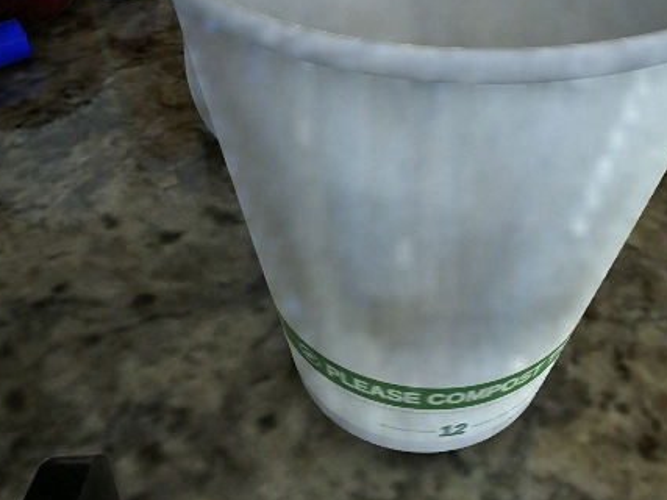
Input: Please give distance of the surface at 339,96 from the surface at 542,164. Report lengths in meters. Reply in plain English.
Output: The segment joining the surface at 339,96 and the surface at 542,164 has a length of 0.025 m.
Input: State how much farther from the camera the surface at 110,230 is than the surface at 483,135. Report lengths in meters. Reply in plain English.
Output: Along the optical axis, the surface at 110,230 is offset behind the surface at 483,135 by 0.128 m.
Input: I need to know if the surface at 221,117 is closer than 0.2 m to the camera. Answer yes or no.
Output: Yes
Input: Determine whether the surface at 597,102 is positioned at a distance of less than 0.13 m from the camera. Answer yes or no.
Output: Yes
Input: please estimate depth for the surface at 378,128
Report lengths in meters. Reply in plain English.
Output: The surface at 378,128 appears at a camera distance of 0.082 m.
